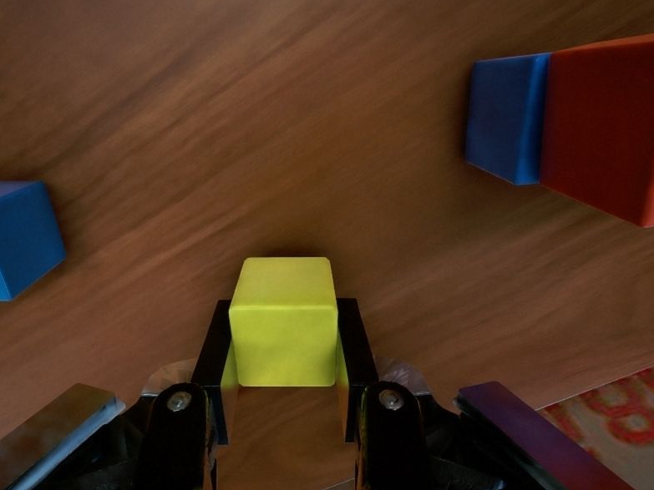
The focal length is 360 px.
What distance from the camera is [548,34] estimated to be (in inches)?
4.23

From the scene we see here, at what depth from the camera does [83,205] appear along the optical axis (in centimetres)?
11.4

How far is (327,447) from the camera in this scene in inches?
6.81

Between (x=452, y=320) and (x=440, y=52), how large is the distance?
9.6 cm

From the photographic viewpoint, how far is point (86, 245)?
0.120 meters

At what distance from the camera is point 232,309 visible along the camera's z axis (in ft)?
0.296

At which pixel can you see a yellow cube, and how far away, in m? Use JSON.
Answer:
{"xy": [281, 294], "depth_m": 0.096}

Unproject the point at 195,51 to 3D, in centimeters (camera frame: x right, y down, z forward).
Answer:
(-3.8, -5.5, 9.9)

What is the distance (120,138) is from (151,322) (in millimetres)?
71

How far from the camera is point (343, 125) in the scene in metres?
0.112

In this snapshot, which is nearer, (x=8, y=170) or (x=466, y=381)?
(x=8, y=170)

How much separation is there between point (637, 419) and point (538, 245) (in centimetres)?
10.5

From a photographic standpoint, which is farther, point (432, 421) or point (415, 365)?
point (415, 365)

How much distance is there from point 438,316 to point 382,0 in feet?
0.358

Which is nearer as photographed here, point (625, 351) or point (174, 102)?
point (174, 102)

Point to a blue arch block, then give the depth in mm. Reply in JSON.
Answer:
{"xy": [497, 152], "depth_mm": 99}

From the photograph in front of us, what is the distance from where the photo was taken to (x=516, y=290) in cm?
14.3

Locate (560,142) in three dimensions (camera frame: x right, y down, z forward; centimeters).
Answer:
(4.9, -2.2, 8.2)

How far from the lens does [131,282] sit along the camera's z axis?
12.8 centimetres
